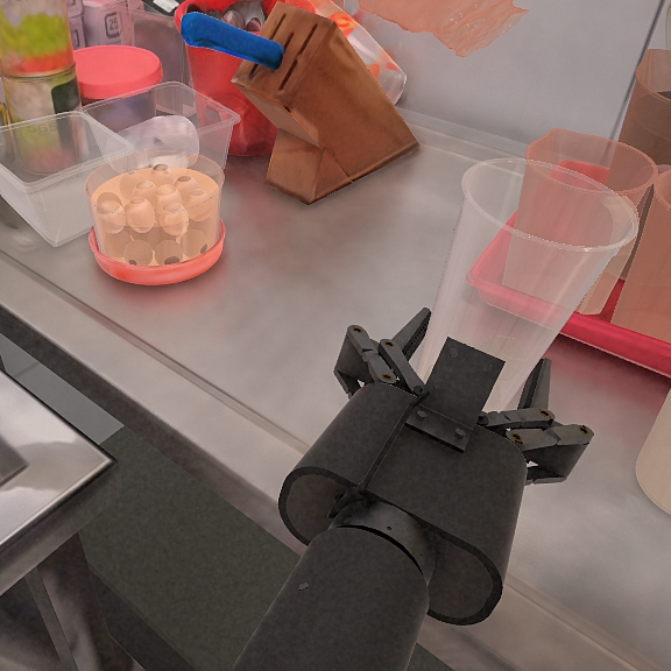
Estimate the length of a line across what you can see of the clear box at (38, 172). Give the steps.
Actual span ≈ 13.1 cm
Opposite edges: (8, 203), (93, 118)
Span in the image = √((93 - 8)² + (203 - 118)²) = 120 px
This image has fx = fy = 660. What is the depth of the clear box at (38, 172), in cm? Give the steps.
Depth = focal length · actual span / span in the image = 660 · 13.1 / 120 = 72.0 cm
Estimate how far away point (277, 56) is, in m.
0.621
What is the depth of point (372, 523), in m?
0.242
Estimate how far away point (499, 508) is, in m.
0.263
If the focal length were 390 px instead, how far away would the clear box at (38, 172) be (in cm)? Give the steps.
Depth = focal length · actual span / span in the image = 390 · 13.1 / 120 = 42.6 cm
